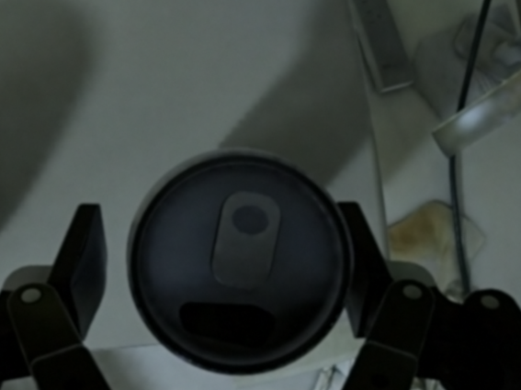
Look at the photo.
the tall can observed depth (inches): 4.4
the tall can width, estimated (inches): 2.1
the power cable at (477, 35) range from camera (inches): 17.7
